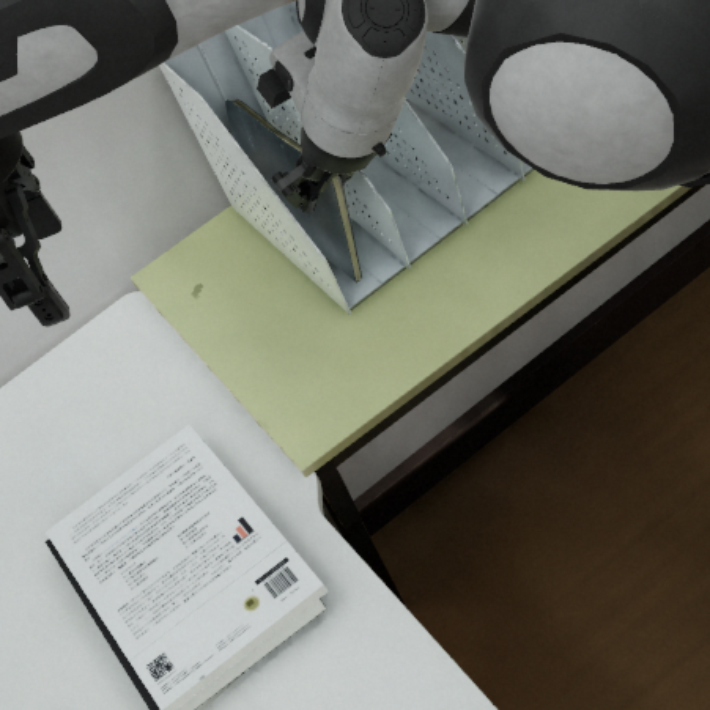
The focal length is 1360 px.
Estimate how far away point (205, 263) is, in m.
1.588
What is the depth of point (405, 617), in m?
1.233
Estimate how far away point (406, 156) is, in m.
1.508
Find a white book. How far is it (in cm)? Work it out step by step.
Pixel: (205, 595)
Endpoints: (105, 625), (258, 506)
Span in the image = sqrt((258 - 105)^2 + (625 - 506)^2) = 194 px
True span: about 18.2 cm
Depth = focal length * true span / span in the image = 1360 * 18.2 / 194 = 127.6 cm
